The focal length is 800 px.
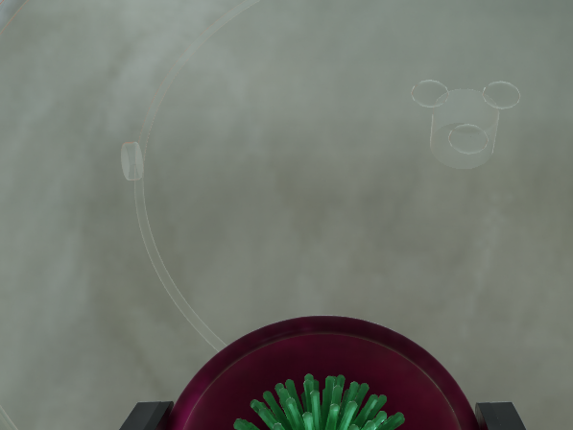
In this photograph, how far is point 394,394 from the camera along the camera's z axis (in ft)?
0.55

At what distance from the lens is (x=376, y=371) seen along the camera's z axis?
6.61 inches

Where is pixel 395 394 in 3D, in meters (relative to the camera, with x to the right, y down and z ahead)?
(0.023, 0.038, 0.168)

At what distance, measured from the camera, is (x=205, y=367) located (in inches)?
6.13

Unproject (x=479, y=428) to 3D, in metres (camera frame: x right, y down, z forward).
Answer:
(0.036, 0.039, 0.145)

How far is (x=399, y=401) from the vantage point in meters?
0.17

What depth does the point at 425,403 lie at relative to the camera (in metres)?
0.16

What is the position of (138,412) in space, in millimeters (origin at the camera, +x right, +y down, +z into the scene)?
(-27, 36, 149)

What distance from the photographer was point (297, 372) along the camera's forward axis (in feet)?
0.56

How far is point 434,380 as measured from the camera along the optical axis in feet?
0.50

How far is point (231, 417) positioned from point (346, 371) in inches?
1.02

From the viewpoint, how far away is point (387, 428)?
0.15 m

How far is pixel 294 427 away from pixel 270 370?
2.1 cm

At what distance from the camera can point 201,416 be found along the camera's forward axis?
0.16 m

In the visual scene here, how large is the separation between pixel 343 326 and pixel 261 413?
0.083 ft
